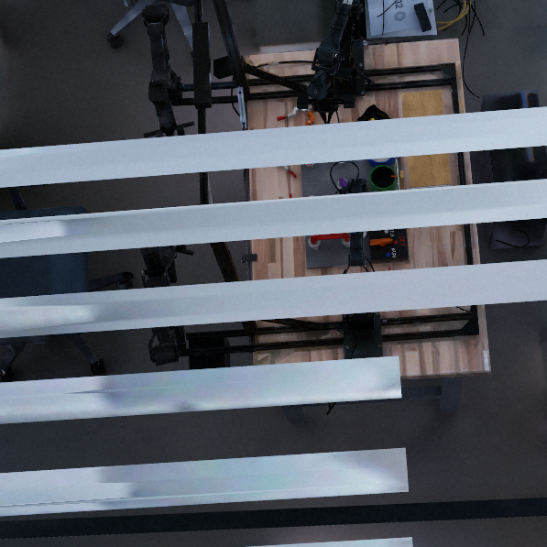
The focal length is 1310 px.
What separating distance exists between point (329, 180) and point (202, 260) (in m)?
1.002

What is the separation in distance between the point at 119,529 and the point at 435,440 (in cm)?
125.4

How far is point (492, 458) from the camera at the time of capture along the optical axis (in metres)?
4.960

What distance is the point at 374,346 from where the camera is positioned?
4.278 m

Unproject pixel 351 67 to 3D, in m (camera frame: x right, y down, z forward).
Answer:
(0.264, -0.698, 4.442)

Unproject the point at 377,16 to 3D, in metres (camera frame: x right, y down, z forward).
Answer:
(0.437, -1.077, 5.489)

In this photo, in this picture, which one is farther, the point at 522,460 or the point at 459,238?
the point at 522,460

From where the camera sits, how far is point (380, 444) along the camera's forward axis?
501.9 cm

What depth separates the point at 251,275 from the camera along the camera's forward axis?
14.528 feet

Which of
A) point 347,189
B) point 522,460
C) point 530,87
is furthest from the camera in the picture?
point 530,87

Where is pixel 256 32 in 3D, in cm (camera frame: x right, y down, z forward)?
(-7.5, -103.5, 564.8)

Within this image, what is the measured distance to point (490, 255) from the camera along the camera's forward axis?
522.2cm

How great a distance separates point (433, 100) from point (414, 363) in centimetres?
88.5

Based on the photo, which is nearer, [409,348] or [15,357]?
[409,348]

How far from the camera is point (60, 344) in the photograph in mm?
5276

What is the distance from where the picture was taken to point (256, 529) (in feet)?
16.277

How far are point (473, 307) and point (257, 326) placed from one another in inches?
28.04

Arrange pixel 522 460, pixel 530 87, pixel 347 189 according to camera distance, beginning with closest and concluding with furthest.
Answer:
pixel 347 189 < pixel 522 460 < pixel 530 87

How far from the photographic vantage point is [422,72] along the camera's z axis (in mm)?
4607

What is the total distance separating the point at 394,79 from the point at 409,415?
51.51 inches

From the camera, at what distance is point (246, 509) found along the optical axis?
498.9cm

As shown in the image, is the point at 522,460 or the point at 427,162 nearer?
the point at 427,162

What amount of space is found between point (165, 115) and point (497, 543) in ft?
6.574
